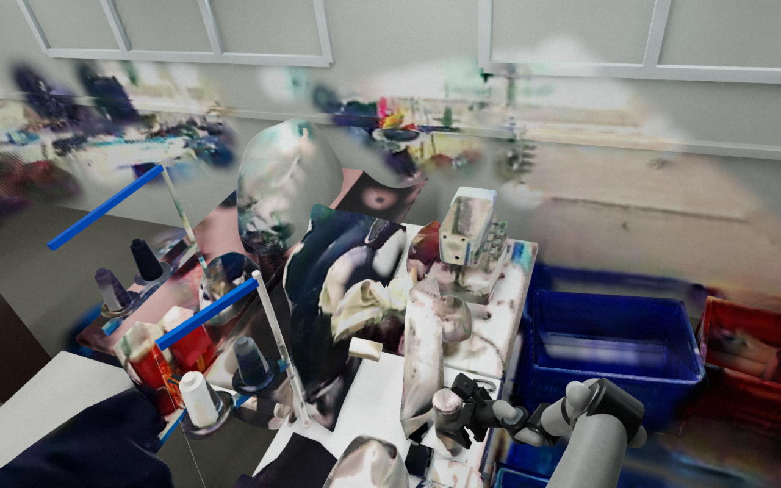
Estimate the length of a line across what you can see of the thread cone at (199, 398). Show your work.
Actual span ≈ 6.1 cm
Edge pixels: (185, 404), (215, 392)
Apparent span = √((215 - 185)² + (404 - 392)²) = 32 px
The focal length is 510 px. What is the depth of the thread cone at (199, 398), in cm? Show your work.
Depth = focal length × actual span / apparent span = 510 × 6.1 / 32 = 97.2 cm
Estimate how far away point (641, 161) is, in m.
2.08
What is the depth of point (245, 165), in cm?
186.7
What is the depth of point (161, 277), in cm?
147.0
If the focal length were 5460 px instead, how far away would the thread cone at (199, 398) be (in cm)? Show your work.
Depth = focal length × actual span / apparent span = 5460 × 6.1 / 32 = 1040.8 cm
